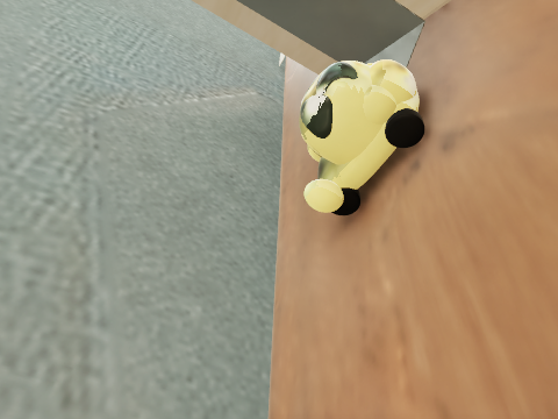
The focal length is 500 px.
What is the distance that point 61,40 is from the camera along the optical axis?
0.237 metres

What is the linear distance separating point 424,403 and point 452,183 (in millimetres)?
40

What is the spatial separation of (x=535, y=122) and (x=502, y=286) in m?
0.028

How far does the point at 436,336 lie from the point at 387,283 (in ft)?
0.070

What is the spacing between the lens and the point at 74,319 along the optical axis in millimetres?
132

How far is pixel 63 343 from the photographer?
0.126 m

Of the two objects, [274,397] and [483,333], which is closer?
[483,333]

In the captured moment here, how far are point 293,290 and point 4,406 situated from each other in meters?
0.074

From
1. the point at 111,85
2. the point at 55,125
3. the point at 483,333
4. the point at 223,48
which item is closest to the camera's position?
the point at 483,333

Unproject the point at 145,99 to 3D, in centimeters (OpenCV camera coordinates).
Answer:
(-6.2, -5.2, 23.6)

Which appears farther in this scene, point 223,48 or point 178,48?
point 223,48

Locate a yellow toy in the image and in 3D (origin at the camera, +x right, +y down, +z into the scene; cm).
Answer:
(367,98), at (1.9, -2.4, 10.7)

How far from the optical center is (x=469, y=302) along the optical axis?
74 mm

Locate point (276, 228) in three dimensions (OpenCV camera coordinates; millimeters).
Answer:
(-1, 8, 211)

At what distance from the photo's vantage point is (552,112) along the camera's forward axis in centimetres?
7.5

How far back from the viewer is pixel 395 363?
3.32 inches

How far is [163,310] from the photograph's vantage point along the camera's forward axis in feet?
0.489

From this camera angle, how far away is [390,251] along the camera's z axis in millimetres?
102
